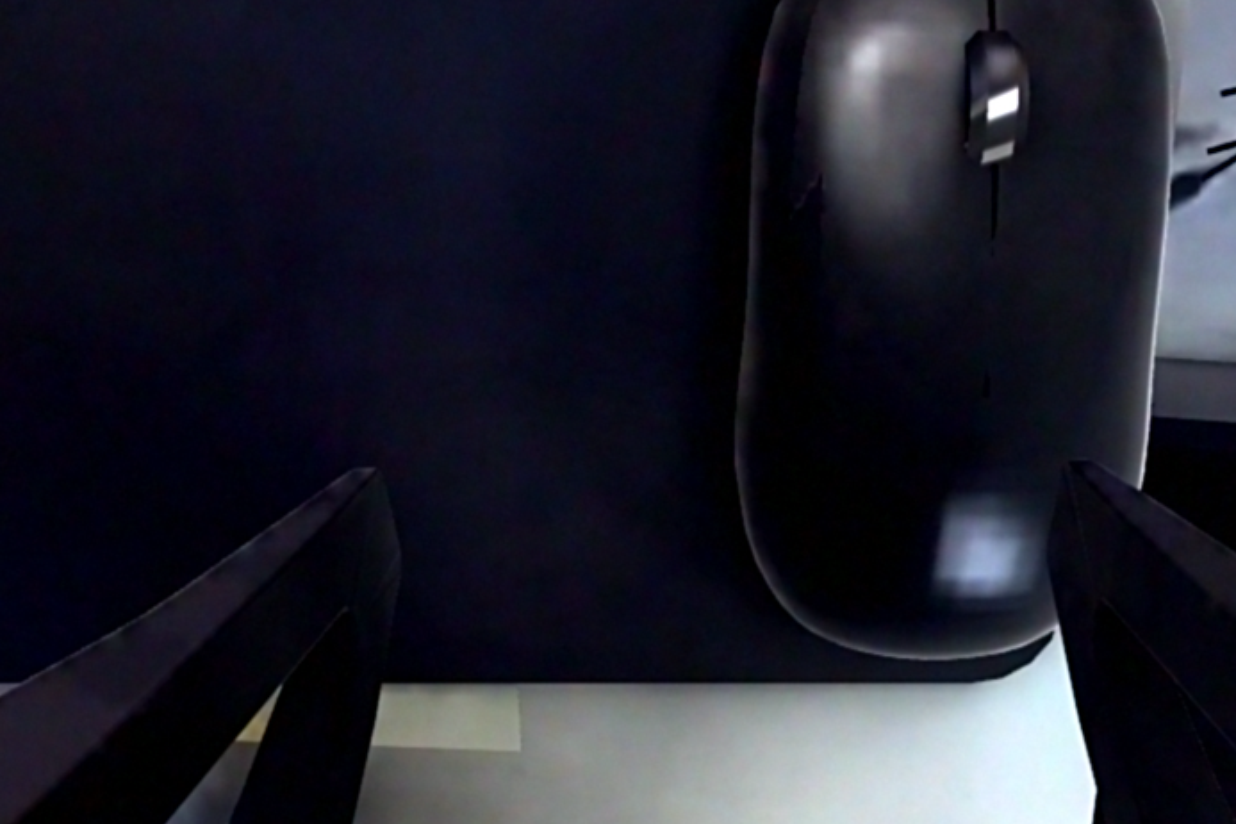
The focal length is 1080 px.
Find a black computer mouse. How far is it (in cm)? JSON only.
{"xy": [930, 448], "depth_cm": 13.8}
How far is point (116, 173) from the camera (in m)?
0.169
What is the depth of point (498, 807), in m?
0.208
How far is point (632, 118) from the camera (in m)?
0.164
